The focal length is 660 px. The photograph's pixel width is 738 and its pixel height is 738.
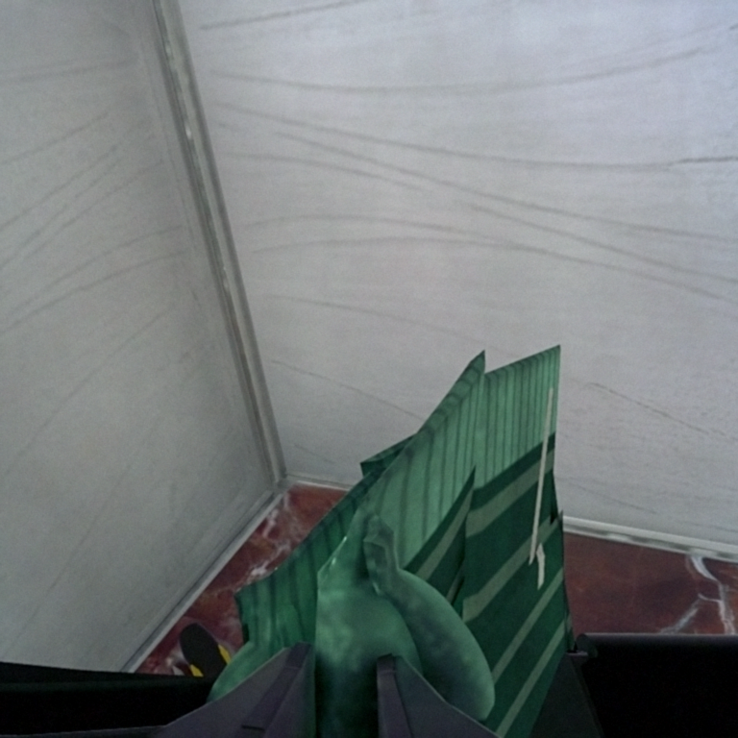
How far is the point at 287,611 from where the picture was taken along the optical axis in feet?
0.512

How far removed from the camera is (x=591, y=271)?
1.743 ft

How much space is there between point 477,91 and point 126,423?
0.405 m

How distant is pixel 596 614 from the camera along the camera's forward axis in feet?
1.717

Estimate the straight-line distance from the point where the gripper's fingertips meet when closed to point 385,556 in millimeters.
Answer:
18

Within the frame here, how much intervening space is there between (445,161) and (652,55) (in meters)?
0.165

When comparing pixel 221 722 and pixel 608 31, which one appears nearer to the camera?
pixel 221 722

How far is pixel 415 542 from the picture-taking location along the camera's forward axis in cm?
14.9

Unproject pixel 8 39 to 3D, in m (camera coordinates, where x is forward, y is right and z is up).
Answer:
(0.458, -0.251, 0.229)

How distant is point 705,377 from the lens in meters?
0.534

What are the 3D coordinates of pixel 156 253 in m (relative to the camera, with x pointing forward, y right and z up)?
(0.604, -0.195, 0.106)

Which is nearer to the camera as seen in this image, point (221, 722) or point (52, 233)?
point (221, 722)

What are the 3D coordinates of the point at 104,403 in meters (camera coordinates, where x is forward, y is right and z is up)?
(0.563, -0.226, -0.029)

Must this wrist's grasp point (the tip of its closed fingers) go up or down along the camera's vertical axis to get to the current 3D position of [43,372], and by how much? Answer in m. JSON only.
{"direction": "up", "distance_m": 0.046}

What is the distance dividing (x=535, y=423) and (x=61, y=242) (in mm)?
427

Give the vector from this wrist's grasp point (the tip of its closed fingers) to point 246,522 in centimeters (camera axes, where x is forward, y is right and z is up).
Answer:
(58.3, -12.6, -11.5)

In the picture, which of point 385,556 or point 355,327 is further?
point 355,327

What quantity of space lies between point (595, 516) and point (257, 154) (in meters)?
0.472

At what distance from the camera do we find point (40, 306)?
1.638 ft

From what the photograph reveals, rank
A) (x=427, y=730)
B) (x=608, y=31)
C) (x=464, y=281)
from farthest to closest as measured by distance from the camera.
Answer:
1. (x=464, y=281)
2. (x=608, y=31)
3. (x=427, y=730)

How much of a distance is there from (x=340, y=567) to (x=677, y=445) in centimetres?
53.2

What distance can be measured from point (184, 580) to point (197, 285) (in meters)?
0.302

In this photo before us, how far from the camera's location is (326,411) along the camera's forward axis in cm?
72.5

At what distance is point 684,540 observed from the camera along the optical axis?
0.584m

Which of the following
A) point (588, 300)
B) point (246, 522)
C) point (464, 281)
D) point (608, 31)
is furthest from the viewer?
point (246, 522)

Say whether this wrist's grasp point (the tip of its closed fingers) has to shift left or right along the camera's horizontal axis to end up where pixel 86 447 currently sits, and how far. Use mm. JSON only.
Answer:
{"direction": "left", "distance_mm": 231}

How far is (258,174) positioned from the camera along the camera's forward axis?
2.019 ft
